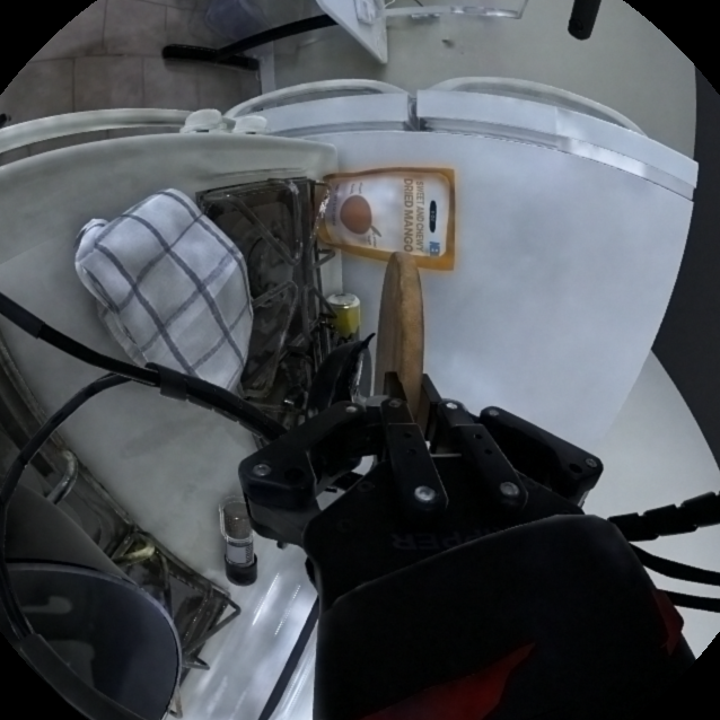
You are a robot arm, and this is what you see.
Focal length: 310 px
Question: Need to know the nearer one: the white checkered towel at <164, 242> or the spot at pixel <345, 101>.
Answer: the white checkered towel at <164, 242>

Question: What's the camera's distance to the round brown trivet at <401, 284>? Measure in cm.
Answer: 16.9 cm

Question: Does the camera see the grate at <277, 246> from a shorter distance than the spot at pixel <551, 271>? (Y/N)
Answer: Y

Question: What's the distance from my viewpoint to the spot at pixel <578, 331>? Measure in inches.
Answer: 18.0 in

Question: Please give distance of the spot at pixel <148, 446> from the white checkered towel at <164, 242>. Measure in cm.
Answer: 15.8 cm

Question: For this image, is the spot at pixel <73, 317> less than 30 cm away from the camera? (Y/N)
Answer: Y

